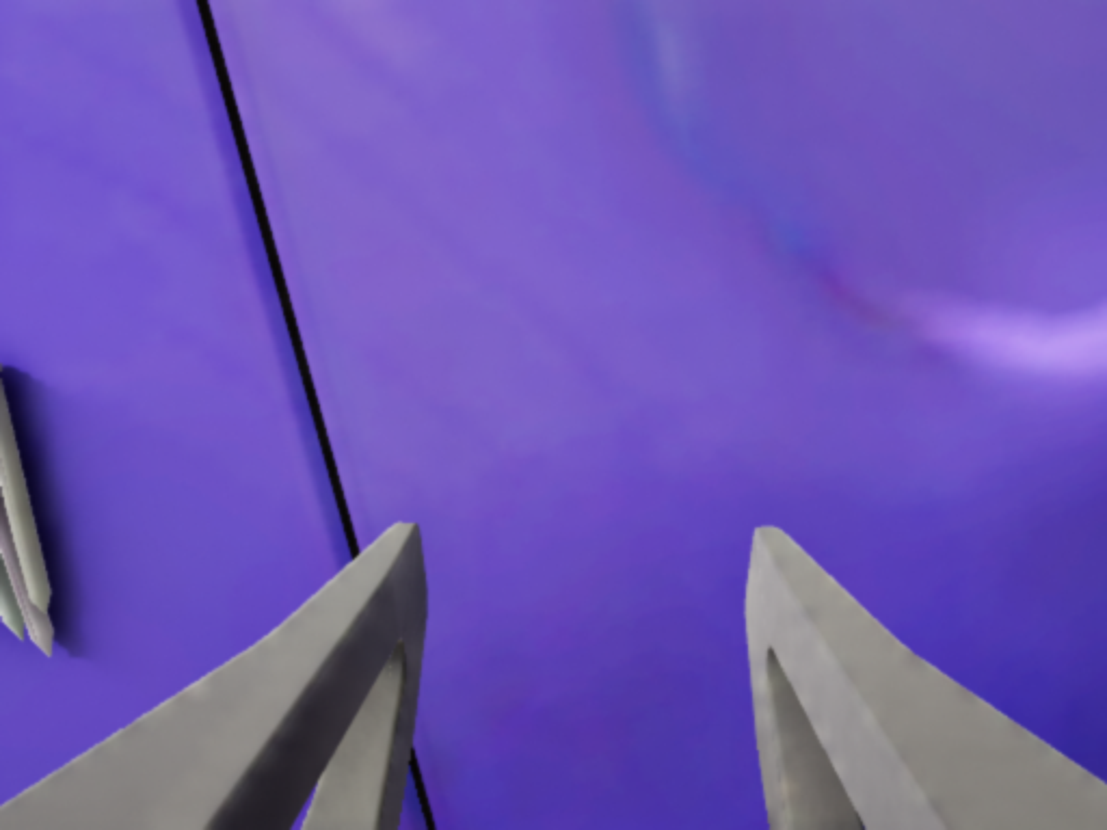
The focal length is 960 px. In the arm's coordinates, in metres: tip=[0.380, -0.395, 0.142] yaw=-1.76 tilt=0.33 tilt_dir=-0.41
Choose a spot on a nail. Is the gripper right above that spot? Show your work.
Nail: at (7, 550)
Going straight down, the gripper lands at: (566, 433)
Offset right in the image ≈ -0.102 m
Offset up in the image ≈ -0.019 m
Image right, in the arm's axes = (cos(yaw), sin(yaw)) = (cos(-1.76), sin(-1.76)) = (-0.188, -0.982)
Image up, in the arm's axes = (-sin(yaw), cos(yaw)) = (0.982, -0.188)
Move = offset right × image right + offset up × image up = -0.102 × (-0.188, -0.982) + (-0.019) × (0.982, -0.188) = (0.001, 0.104) m
New position = tip + move = (0.380, -0.395) + (0.001, 0.104) = (0.381, -0.291) m
Distance to move = √(0.001² + 0.104²) = 0.104 m
Lined up (within 0.02 m)? 0.104 ≥ 0.02, so no
